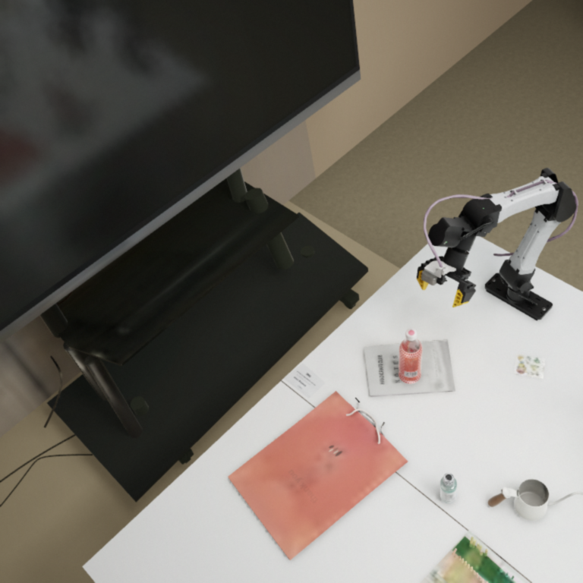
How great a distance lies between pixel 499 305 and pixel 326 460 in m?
0.716

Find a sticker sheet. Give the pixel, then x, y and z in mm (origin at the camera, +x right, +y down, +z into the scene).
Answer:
[527, 362], at (671, 201, 2091)

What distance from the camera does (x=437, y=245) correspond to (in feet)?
6.040

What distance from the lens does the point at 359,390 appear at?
2.124 m

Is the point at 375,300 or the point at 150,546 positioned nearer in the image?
the point at 150,546

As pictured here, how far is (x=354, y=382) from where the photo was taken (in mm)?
2142

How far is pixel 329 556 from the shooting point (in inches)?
72.57

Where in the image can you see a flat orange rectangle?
[342, 455]

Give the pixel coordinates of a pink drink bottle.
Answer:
(409, 376)

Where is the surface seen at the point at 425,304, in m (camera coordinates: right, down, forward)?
(0.413, 0.041, 2.274)

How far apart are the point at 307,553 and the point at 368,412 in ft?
1.390

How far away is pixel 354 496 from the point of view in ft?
6.276

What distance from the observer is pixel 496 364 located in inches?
82.89

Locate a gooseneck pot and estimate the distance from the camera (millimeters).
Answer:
[531,490], 1859 millimeters

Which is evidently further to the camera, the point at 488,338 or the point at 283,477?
the point at 488,338

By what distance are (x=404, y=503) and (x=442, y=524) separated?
0.351 ft

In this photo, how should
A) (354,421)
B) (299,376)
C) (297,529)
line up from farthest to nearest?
(299,376) → (354,421) → (297,529)

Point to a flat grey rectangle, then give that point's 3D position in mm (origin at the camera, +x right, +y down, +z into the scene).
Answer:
(389, 356), at (287, 191, 2168)

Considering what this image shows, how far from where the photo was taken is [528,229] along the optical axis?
2.025 m

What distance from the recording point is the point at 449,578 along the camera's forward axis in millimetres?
1758

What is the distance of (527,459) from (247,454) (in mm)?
750

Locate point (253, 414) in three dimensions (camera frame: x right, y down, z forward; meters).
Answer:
(-0.109, 0.354, 2.130)
